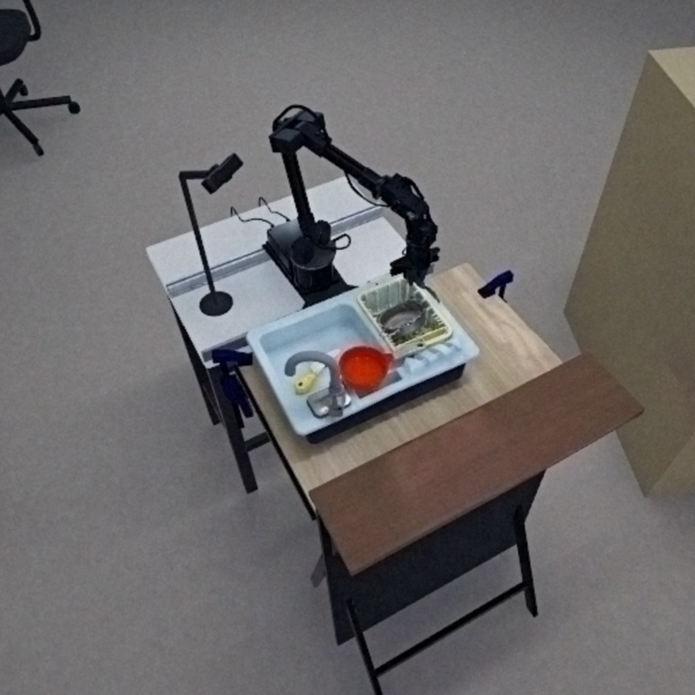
Along the camera's viewing axis, the spot at pixel (413, 234) is 1.18 m out.
The estimated depth of the silver metal pot at (396, 315) from the camera is 1.38 m.
The spot at pixel (456, 338) sits 1.28 m from the camera.
Measured from the camera, the orange kitchen utensil at (358, 370) is 1.26 m away.
The image puts the spot at pixel (397, 262) at a depth of 1.24 m.
